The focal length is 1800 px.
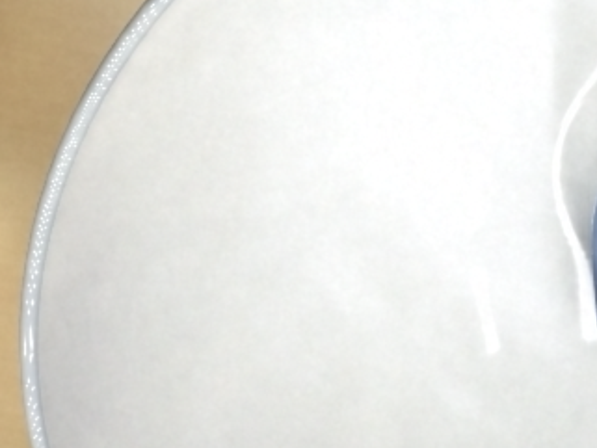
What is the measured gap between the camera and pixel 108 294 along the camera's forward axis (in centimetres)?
24.8

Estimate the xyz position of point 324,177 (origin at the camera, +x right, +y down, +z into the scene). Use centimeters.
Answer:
(0.4, -0.7, 27.4)

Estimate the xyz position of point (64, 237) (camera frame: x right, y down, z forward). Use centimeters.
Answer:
(-2.9, 0.2, 23.2)

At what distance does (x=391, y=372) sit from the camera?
11.49 inches

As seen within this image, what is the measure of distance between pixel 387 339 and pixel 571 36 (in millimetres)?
57

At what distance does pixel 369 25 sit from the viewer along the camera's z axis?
0.257 meters

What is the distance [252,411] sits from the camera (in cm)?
27.7

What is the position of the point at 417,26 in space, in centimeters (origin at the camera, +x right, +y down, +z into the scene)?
(1.7, -2.9, 26.4)

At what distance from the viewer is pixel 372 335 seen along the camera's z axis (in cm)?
28.9

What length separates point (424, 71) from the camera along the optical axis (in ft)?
0.893

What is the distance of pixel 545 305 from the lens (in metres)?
0.300

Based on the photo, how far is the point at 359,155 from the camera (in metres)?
0.276

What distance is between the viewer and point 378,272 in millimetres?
288
